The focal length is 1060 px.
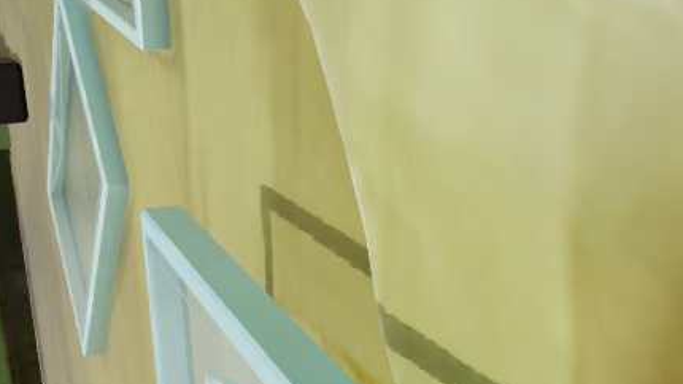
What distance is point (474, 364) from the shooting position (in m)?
0.198

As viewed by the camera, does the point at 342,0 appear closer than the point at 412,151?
No

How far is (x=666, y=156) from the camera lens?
5.73 inches

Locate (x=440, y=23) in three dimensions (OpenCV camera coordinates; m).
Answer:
(0.017, -0.029, 0.188)

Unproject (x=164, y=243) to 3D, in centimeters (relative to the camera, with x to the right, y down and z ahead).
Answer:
(-4.9, 1.5, 30.6)

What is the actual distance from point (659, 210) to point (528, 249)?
3.4 cm

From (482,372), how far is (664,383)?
53 millimetres

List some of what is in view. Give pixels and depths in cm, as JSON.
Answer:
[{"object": "clear framed panel", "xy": [83, 118], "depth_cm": 61.7}, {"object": "translucent plastic sheet", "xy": [593, 372], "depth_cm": 16.4}]

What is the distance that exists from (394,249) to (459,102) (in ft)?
0.169

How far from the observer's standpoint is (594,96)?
0.157 metres

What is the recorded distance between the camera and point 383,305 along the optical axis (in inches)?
9.20

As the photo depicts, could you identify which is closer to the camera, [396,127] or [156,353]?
[396,127]

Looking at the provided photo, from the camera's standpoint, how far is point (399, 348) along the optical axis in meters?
0.227

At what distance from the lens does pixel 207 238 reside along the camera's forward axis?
303mm

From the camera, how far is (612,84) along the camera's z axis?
0.154 metres

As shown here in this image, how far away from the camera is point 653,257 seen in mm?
148

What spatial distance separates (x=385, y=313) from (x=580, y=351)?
0.237 ft

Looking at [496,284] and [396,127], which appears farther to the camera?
[396,127]
